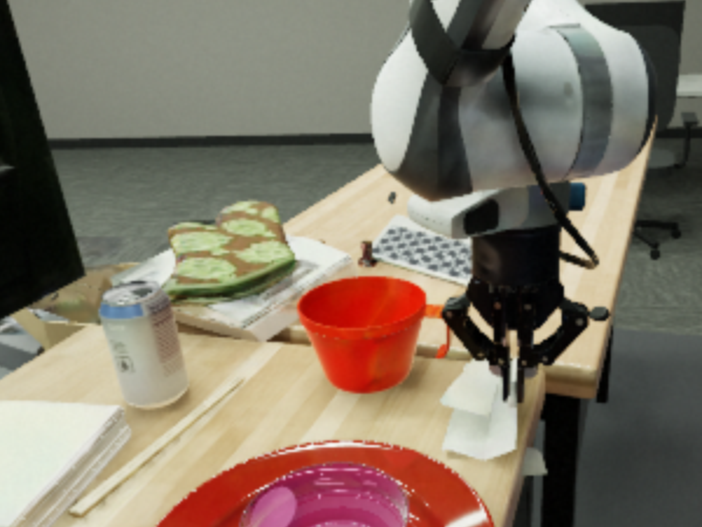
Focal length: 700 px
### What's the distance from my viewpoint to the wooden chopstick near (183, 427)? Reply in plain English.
Close to 0.686m.

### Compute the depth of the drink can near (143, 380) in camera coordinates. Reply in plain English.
Roughly 0.713m from the viewpoint.

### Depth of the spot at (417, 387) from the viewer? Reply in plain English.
0.720m or so.

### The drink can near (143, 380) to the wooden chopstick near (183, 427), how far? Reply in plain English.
My estimate is 0.066m.

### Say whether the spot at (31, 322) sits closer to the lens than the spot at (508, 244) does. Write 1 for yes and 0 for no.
0

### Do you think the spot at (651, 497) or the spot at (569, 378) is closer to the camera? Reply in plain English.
the spot at (569, 378)

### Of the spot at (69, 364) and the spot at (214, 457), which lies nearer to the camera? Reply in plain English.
Pretty sure it's the spot at (214, 457).

